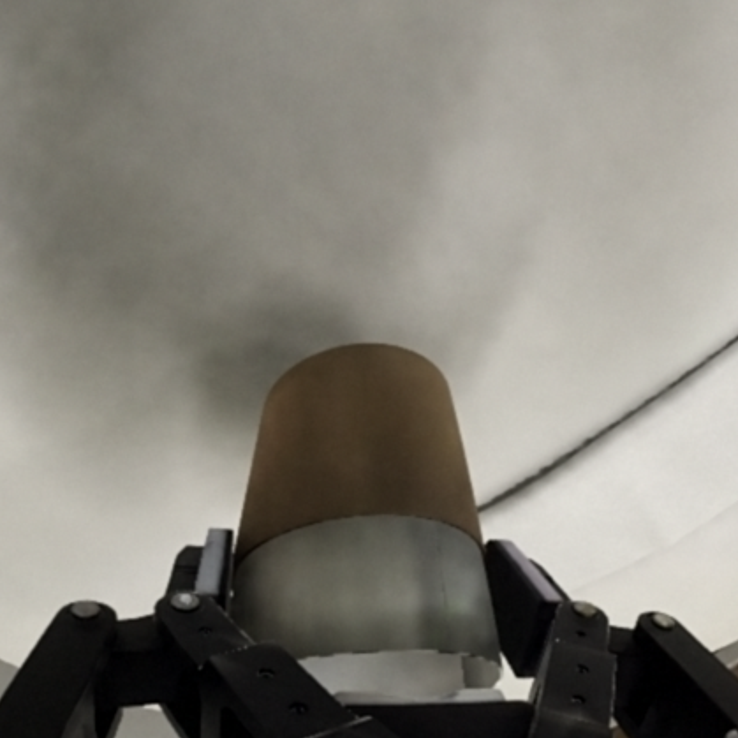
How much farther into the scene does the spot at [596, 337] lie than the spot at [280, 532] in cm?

9.3 centimeters

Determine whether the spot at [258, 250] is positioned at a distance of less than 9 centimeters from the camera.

No

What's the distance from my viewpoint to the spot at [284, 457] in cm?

15.1 centimeters

